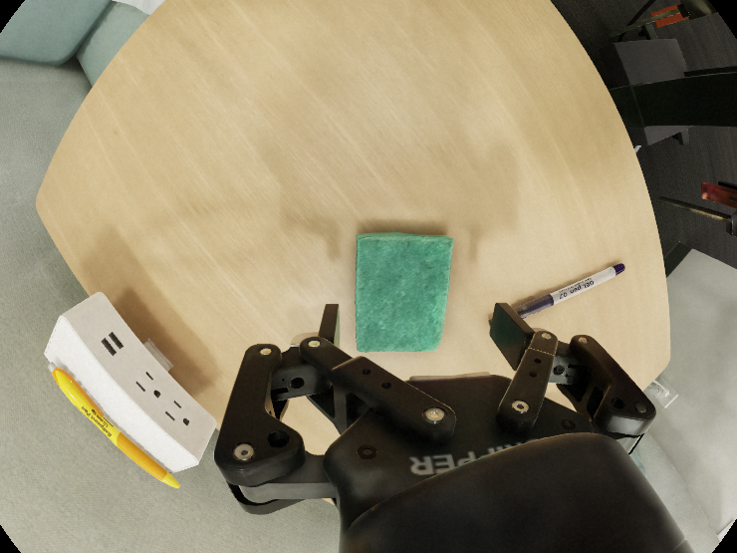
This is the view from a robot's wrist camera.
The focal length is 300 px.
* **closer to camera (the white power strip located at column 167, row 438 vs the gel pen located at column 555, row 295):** The white power strip.
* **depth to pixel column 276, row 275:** 206mm.
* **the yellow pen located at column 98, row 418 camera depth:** 139mm.
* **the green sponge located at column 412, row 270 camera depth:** 191mm.
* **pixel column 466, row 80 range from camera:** 166mm.
